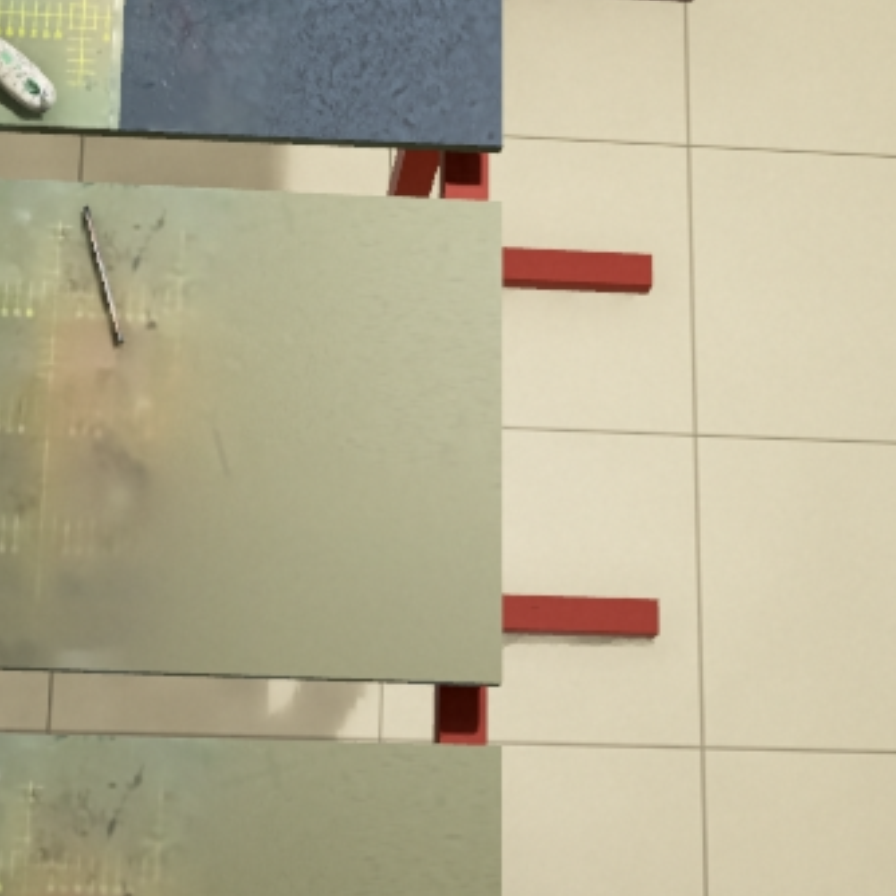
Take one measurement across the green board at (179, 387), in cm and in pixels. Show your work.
Physical size ≈ 40.1 cm
Opposite edges: (170, 675), (186, 187)
Size in the image = sqrt((186 - 170)^2 + (675 - 187)^2) = 488 px
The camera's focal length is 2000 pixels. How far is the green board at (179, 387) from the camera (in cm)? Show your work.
Depth = focal length * physical size / size in the image = 2000 * 40.1 / 488 = 164.3 cm
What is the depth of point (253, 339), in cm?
161.9
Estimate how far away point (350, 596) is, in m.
1.575
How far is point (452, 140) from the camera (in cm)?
167.9
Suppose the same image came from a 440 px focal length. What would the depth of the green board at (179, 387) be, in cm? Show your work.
Depth = focal length * physical size / size in the image = 440 * 40.1 / 488 = 36.2 cm
